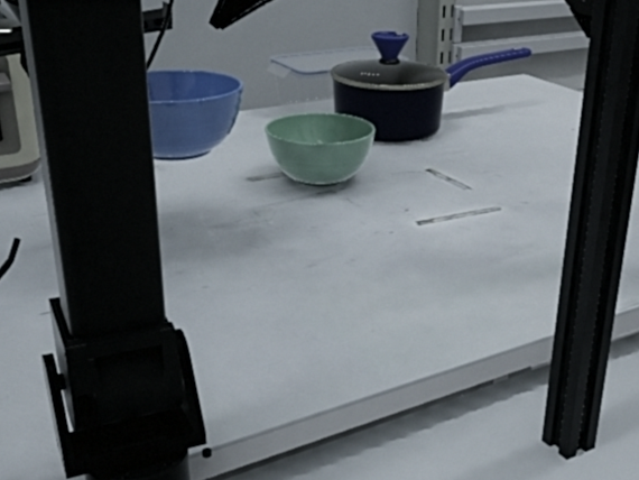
1. Which one is closer to the lens, the dark blue saucepan seen at (x=410, y=111) or pixel (x=156, y=245), in this image?
pixel (x=156, y=245)
2. Which is closer: the cookware seen at (x=389, y=70), pixel (x=268, y=224)?
pixel (x=268, y=224)
3. pixel (x=168, y=190) or pixel (x=234, y=20) nearer to camera
pixel (x=234, y=20)
4. Can you measure the dark blue saucepan seen at (x=410, y=111) to the cookware seen at (x=389, y=70), in centimetres? Round it. Digits only.
7
